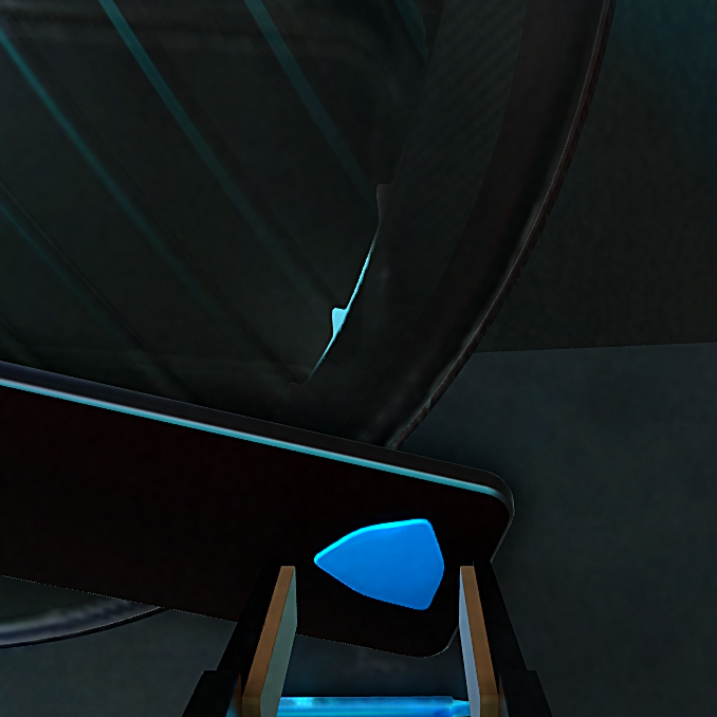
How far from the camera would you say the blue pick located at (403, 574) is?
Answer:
18.5 centimetres
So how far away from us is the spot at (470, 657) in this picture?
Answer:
15.0 centimetres
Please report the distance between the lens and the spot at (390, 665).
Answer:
22.5 centimetres
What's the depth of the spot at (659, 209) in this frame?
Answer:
13.9 centimetres
